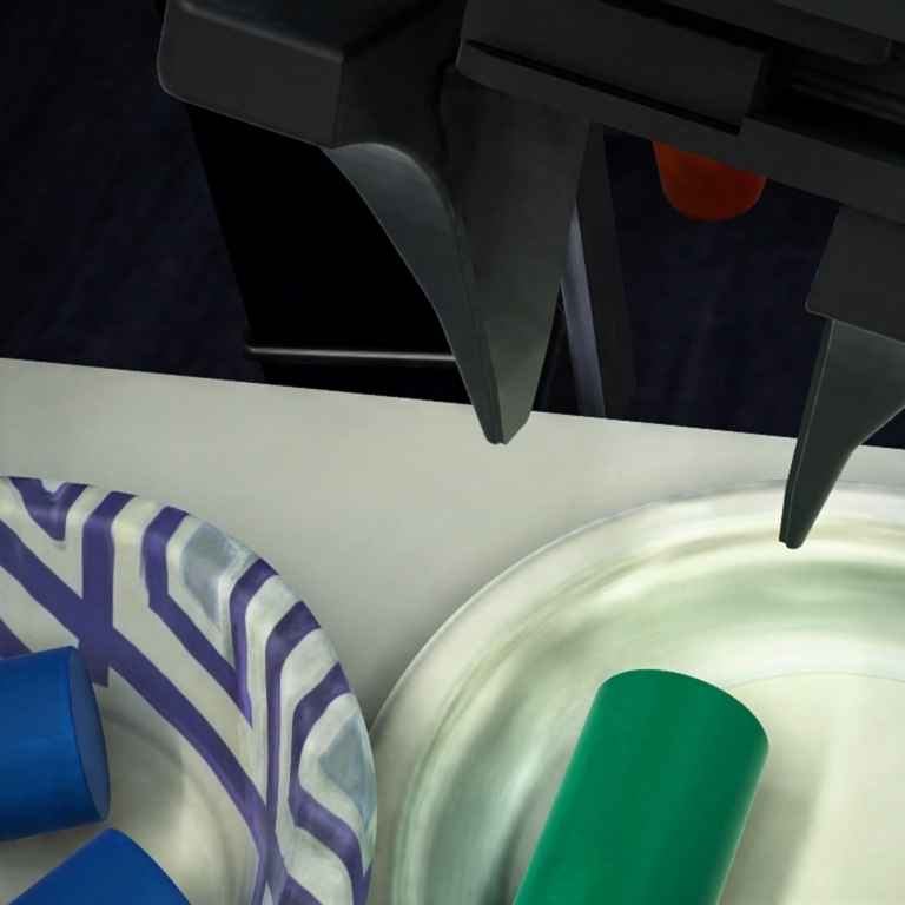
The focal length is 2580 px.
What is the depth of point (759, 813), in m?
0.417
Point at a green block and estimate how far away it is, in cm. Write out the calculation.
Location: (649, 823)
Endpoints: (564, 775), (738, 843)
Span in the image = √((738 - 564)² + (843 - 775)²) = 187 px
Actual span ≈ 2.9 cm
Distance = focal length × actual span / span in the image = 2580 × 2.9 / 187 = 40.0 cm
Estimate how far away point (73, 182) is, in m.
1.730
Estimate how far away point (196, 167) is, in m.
1.726
